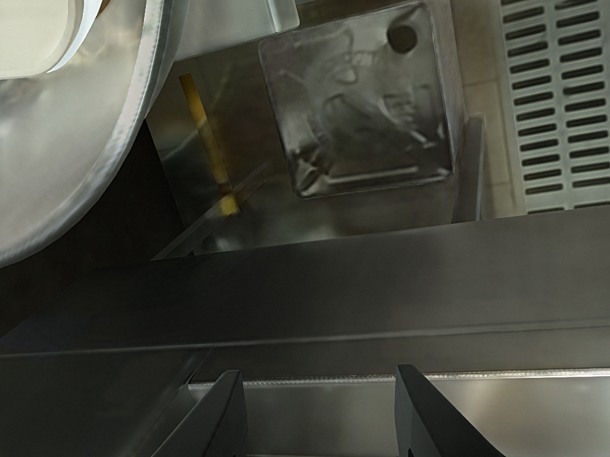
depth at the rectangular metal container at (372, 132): 789 mm
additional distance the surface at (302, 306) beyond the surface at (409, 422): 434 mm
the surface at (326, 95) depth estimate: 787 mm
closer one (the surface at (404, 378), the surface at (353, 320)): the surface at (404, 378)
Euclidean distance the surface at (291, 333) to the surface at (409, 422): 399 mm
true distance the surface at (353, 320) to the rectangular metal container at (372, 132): 379 mm
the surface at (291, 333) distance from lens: 485 mm
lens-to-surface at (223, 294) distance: 595 mm
